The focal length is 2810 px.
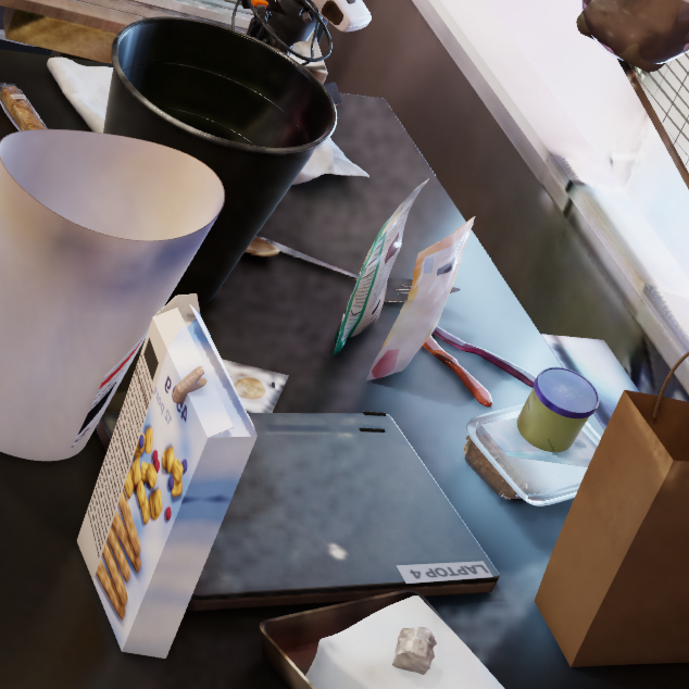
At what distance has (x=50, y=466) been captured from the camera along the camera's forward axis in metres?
3.015

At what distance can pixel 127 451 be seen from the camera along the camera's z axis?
2813mm

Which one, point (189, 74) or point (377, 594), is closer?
point (377, 594)

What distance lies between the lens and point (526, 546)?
126.83 inches

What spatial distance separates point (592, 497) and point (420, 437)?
327mm

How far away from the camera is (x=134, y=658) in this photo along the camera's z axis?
280.6 centimetres

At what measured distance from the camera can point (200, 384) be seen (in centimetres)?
268.8

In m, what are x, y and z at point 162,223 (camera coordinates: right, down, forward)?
(-0.196, -0.130, 3.019)

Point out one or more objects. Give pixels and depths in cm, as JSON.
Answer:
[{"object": "snack pouch", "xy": [355, 315], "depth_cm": 341.4}, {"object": "brown paper bag", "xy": [681, 556], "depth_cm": 303.7}, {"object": "food box", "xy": [187, 477], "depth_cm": 268.0}, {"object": "purple plastic knife", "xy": [510, 368], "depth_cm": 351.5}, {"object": "white translucent bin", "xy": [78, 322], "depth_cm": 288.7}]

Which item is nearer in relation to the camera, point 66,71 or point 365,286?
point 365,286

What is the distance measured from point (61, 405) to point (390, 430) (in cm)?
46.8

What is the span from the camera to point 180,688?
9.165 feet

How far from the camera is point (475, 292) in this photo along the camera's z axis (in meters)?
3.657

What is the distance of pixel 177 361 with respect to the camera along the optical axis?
2720 millimetres

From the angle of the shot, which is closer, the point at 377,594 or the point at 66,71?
the point at 377,594

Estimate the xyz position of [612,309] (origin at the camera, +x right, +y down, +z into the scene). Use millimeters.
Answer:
(426, -56, 4470)

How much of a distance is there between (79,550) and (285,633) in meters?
0.231

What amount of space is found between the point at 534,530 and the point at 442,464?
13.6cm
